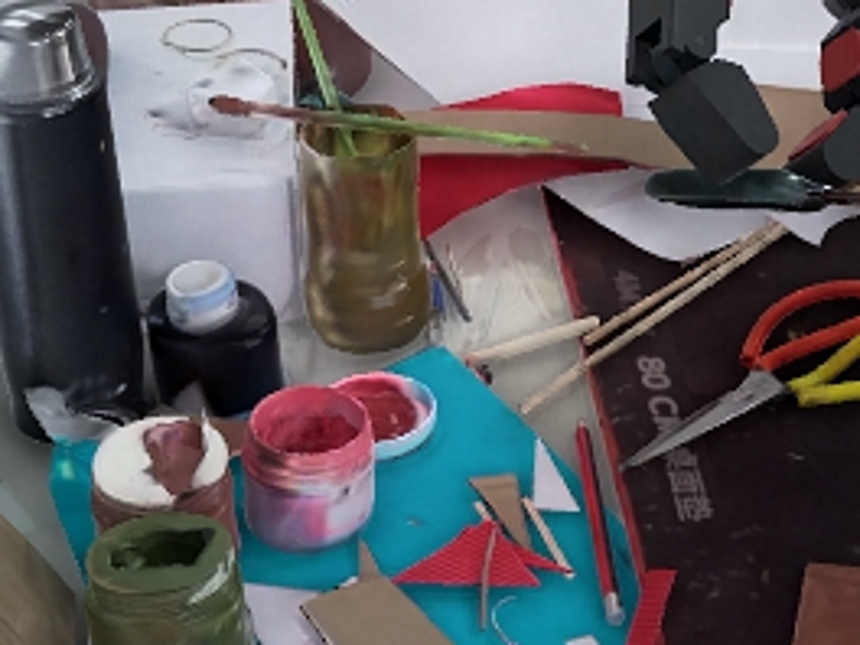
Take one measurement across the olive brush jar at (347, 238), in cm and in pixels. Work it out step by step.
Actual size: about 5.9 cm
Opposite edges: (306, 240), (420, 237)
Apparent size = sqrt((420 - 306)^2 + (240 - 237)^2) = 114 px
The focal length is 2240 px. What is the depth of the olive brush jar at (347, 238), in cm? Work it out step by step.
Depth = focal length * actual size / apparent size = 2240 * 5.9 / 114 = 115.9 cm
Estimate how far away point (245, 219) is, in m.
1.178
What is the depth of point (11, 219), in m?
1.059
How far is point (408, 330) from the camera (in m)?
1.187
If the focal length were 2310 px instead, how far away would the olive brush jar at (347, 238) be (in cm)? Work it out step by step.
Depth = focal length * actual size / apparent size = 2310 * 5.9 / 114 = 119.6 cm
